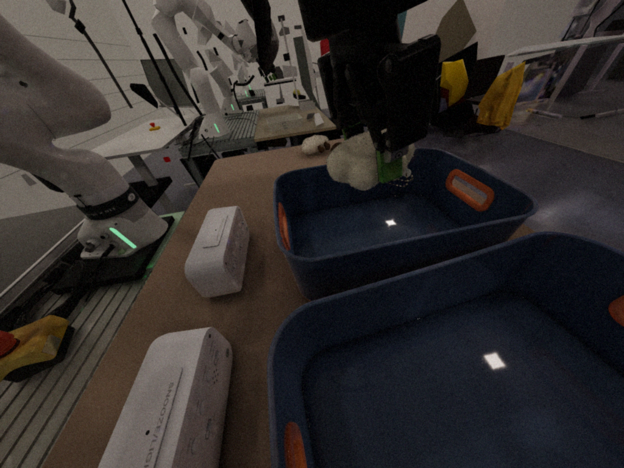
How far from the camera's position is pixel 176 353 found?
0.526 ft

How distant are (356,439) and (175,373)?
147mm

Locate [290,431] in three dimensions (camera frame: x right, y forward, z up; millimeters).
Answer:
(-12, 114, -113)

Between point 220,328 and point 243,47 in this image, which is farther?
point 243,47

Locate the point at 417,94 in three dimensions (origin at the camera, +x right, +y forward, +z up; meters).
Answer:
(0.065, 0.124, 0.087)

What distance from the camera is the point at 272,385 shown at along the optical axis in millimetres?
116

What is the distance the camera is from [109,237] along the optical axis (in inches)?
20.91

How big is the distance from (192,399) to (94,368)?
0.410 m

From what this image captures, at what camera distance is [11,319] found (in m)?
0.437

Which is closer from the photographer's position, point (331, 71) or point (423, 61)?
point (423, 61)

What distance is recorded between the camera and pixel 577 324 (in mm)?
185

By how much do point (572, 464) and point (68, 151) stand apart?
82.9 centimetres

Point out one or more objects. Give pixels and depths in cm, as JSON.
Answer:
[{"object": "white plush toy", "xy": [361, 170], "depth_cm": 19.4}, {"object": "white digital clock", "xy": [178, 391], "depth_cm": 14.1}]

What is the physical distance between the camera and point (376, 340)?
0.671ft

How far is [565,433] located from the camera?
0.144m

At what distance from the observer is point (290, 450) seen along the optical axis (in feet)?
0.350

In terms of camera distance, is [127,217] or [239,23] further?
[239,23]

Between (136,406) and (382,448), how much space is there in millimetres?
179
